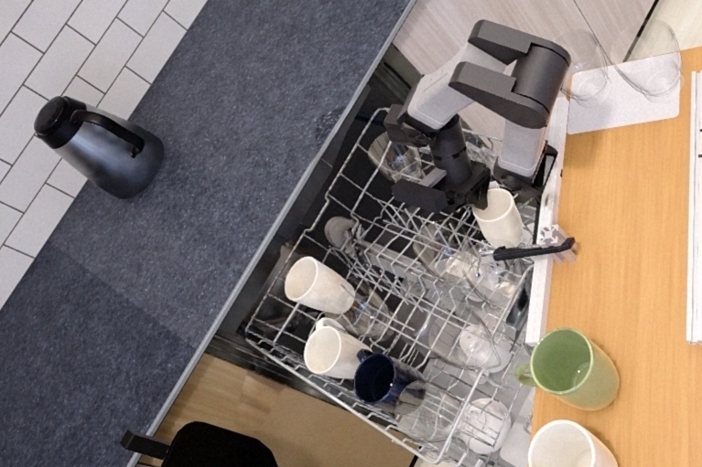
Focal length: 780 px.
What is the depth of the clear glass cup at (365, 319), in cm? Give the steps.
Real size ≈ 13.4 cm
Opposite edges: (333, 287), (385, 339)
Size in the image = √((385 − 333)² + (339 − 287)²) = 74 px
Depth = focal length × real size / size in the image = 780 × 13.4 / 74 = 141.2 cm
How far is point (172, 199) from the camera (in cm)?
150.9
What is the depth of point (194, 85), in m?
1.660
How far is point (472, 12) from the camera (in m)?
1.588
